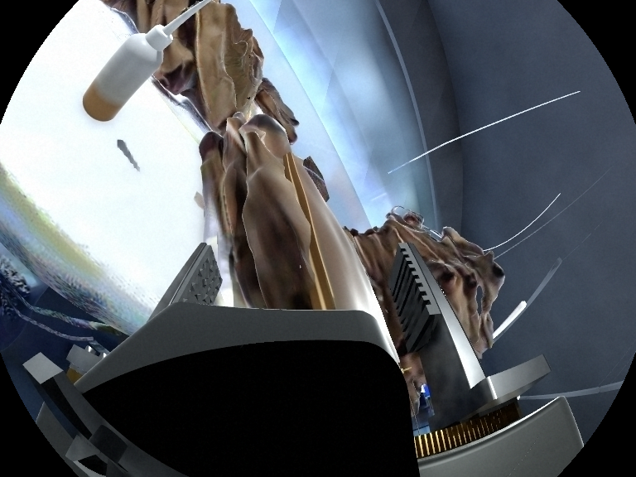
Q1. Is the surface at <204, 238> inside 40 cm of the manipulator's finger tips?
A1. Yes

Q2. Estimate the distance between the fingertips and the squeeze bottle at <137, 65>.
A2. 24.9 cm

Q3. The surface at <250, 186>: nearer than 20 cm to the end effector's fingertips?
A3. Yes

